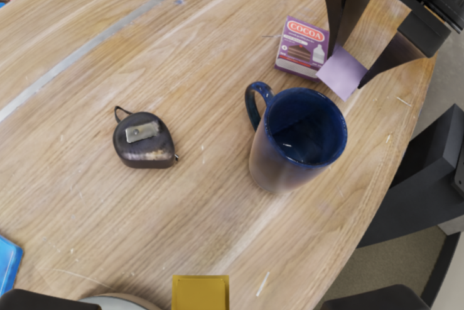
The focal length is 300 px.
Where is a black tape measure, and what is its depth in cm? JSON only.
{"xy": [152, 141], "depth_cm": 31.7}
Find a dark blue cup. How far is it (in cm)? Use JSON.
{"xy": [304, 120], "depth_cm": 30.6}
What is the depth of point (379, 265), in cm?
102.6
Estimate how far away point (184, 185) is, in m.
0.331
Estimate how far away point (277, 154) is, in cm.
23.9
